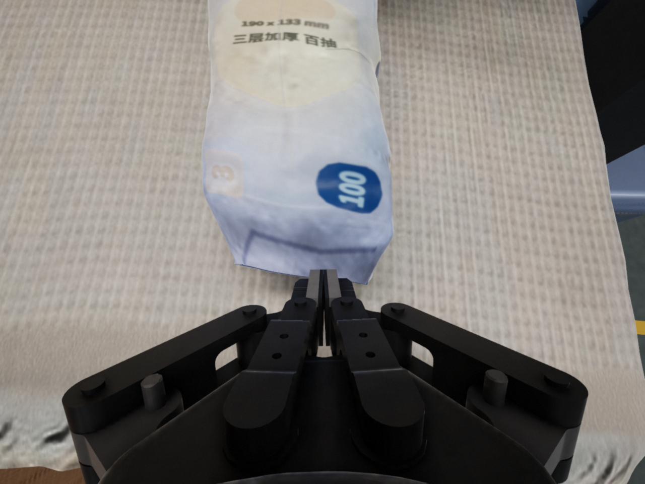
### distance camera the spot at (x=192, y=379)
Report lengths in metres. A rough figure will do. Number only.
0.09

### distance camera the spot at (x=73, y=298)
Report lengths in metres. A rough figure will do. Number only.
0.22

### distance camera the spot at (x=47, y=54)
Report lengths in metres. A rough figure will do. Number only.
0.27

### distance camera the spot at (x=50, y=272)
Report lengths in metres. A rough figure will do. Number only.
0.23

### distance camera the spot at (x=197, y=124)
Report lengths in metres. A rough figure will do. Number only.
0.26

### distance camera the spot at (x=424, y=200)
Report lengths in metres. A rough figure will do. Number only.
0.25

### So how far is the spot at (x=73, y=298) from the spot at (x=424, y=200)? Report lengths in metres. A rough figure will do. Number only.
0.28

